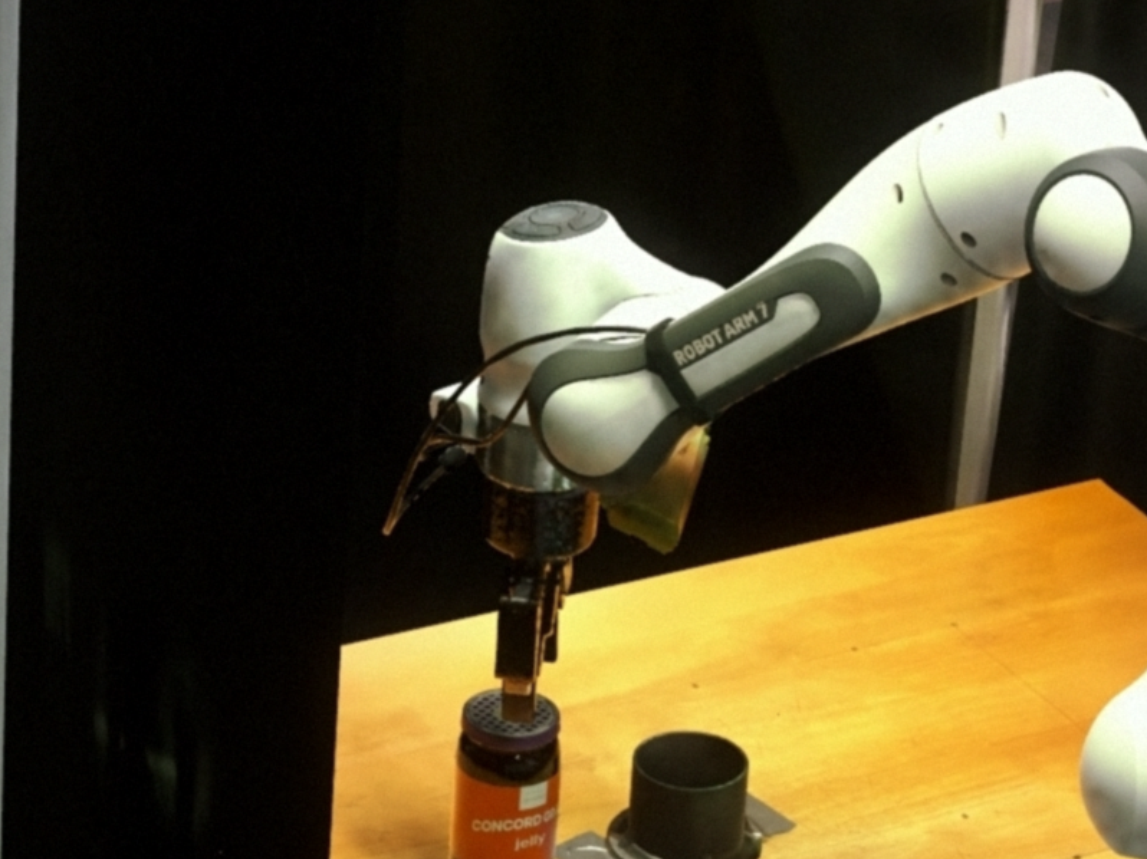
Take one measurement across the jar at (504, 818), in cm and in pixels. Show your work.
Real size ≈ 7.1 cm
Endpoints: (451, 814), (557, 822)
Size in the image = √((557 - 451)² + (822 - 814)²) = 106 px
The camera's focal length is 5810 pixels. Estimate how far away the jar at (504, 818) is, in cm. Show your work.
Distance from the camera = focal length · real size / size in the image = 5810 · 7.1 / 106 = 389.2 cm
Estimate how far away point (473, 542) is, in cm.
457.0
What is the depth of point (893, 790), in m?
4.07
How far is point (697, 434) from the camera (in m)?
3.82
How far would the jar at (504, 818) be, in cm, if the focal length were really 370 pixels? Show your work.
Distance from the camera = focal length · real size / size in the image = 370 · 7.1 / 106 = 24.8 cm
